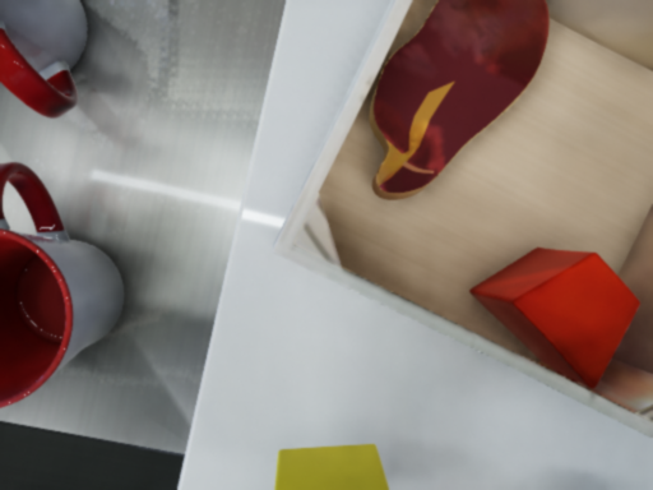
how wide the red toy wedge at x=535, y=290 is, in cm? 4.7
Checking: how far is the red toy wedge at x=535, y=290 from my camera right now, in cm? 16.6
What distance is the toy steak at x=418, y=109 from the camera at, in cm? 18.9
